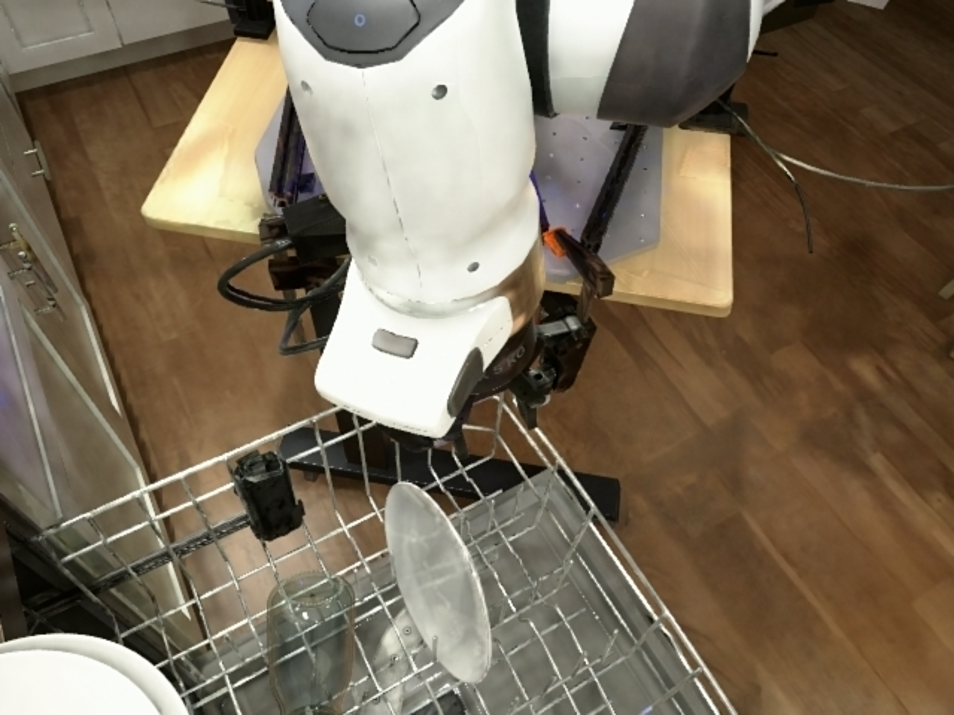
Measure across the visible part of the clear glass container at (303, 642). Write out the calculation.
Actual size ≈ 7.5 cm
Edge pixels: (267, 642), (354, 642)
Size in pixels = 354 - 267 = 87 px
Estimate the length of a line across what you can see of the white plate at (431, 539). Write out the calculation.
Actual size ≈ 20.1 cm
Edge pixels: (405, 481), (472, 683)
Size in pixels = √((472 - 405)² + (683 - 481)²) = 213 px
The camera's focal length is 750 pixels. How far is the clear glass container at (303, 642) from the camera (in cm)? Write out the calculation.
Depth = focal length × actual size / size in pixels = 750 × 7.5 / 87 = 64.7 cm
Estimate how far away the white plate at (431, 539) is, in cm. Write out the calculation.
Depth = focal length × actual size / size in pixels = 750 × 20.1 / 213 = 70.8 cm
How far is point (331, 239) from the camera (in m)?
0.407
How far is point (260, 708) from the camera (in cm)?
112.0
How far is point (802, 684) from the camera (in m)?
1.337
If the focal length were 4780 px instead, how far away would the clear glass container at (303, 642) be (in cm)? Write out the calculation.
Depth = focal length × actual size / size in pixels = 4780 × 7.5 / 87 = 412.1 cm
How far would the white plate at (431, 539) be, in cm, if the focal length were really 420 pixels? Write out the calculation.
Depth = focal length × actual size / size in pixels = 420 × 20.1 / 213 = 39.6 cm
